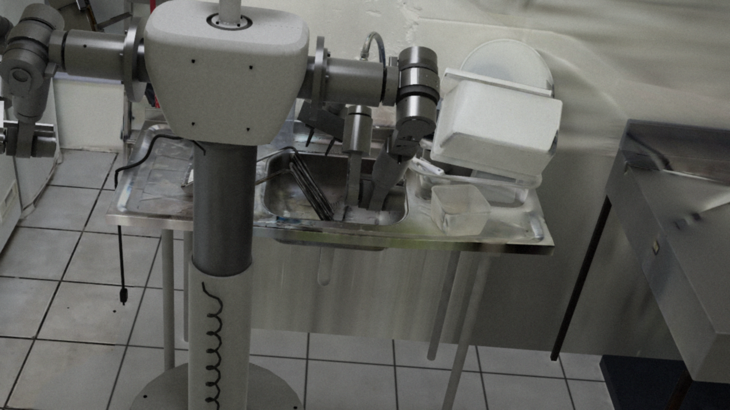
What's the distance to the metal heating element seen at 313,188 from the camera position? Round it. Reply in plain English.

It's about 8 ft away.

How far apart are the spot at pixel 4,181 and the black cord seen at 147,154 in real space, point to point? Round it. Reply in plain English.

The distance is about 4 ft.

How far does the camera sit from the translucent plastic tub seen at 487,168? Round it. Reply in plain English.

Depth: 8 ft.

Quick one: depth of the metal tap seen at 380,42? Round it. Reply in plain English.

Roughly 8 ft.

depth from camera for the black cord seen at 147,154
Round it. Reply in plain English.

It's about 7 ft away.

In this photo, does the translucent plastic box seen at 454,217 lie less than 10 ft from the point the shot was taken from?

Yes.

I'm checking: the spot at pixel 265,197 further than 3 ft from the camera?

Yes.

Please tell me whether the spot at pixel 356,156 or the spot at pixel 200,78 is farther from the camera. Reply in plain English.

The spot at pixel 356,156 lies farther out.

